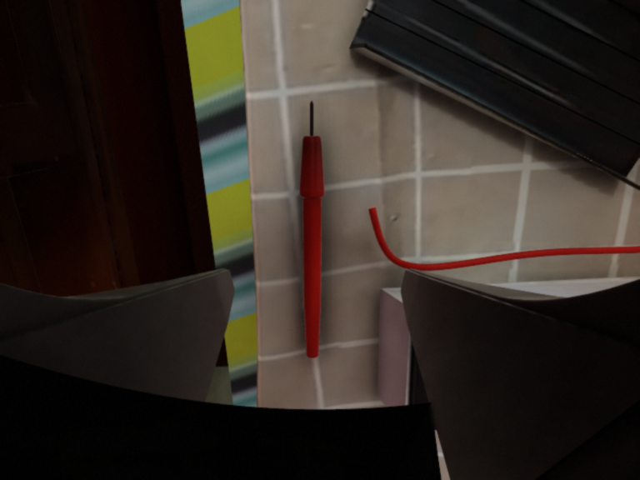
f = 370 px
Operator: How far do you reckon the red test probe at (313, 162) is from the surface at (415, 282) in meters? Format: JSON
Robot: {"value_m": 0.06}
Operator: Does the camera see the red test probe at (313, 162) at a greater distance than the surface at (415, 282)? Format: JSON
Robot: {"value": true}
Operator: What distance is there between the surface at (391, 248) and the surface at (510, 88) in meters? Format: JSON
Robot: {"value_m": 0.08}
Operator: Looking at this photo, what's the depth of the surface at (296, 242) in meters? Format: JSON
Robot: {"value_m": 0.16}
